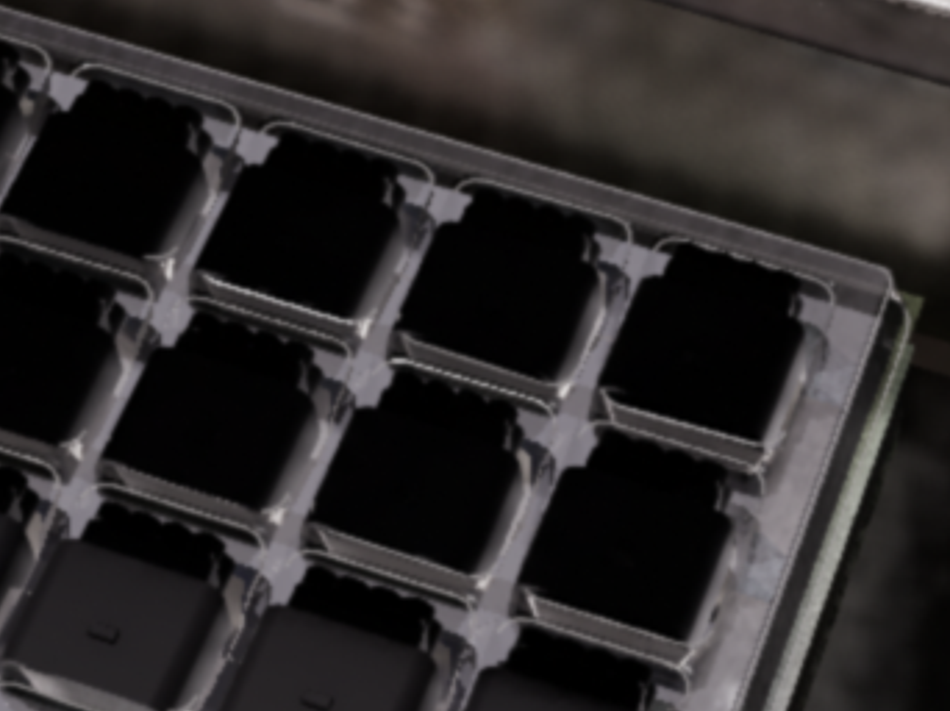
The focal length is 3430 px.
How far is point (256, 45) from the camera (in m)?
1.064
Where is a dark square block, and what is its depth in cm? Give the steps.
Position in the image: (376, 654)
Edge pixels: (250, 642), (438, 705)
Apparent size = sqrt((438 - 250)**2 + (705 - 642)**2) = 198 px
True size ~ 5.3 cm
Depth = focal length * true size / apparent size = 3430 * 5.3 / 198 = 91.8 cm
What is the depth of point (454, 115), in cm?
105.6
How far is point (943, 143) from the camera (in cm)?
97.4
